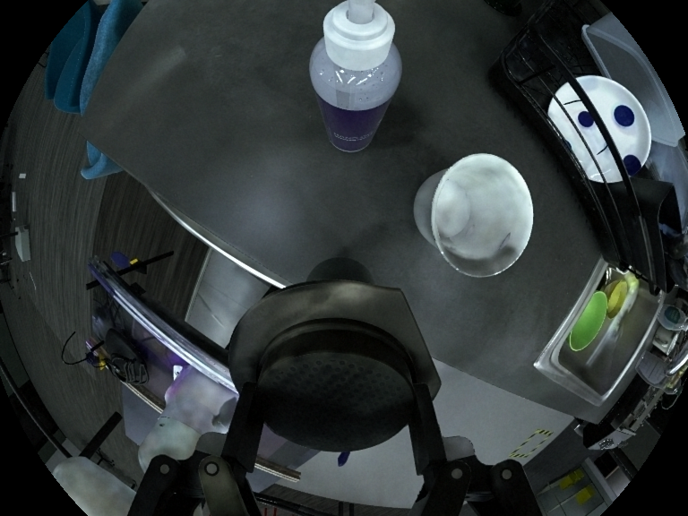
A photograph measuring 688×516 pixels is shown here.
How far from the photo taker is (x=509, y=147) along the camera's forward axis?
0.232 m

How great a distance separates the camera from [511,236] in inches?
6.89

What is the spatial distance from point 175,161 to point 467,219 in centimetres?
34.3

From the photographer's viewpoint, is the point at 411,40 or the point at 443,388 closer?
the point at 411,40

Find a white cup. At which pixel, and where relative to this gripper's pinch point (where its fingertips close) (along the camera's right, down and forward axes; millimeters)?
[480,190], offset (137, -126, 107)

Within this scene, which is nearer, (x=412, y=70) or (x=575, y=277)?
(x=412, y=70)

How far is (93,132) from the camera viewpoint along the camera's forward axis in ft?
0.715

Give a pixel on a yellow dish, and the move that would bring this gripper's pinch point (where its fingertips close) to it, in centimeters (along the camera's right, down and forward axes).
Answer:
(616, 303), offset (79.1, 7.1, 29.6)

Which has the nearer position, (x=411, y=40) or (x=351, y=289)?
(x=351, y=289)

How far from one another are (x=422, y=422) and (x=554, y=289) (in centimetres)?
34.5

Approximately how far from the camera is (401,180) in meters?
0.246

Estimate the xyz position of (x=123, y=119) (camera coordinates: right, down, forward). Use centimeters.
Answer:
(-31.5, -19.8, 21.8)

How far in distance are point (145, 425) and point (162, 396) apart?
1.093 ft

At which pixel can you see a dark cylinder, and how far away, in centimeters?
[295, 302], 9.5 centimeters

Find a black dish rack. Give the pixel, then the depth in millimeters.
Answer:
(526,83), 200 millimeters

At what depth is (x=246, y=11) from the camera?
0.618 feet

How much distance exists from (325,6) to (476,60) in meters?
0.192

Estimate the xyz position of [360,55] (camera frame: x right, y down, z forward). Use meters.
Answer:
(0.006, -0.075, 0.072)

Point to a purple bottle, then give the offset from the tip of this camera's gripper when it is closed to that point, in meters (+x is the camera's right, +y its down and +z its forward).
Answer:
[349, 68], offset (0.006, -0.138, -0.024)

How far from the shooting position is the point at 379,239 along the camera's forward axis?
0.262 m

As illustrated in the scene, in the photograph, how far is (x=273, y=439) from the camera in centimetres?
44.3

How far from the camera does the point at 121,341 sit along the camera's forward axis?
0.366 m
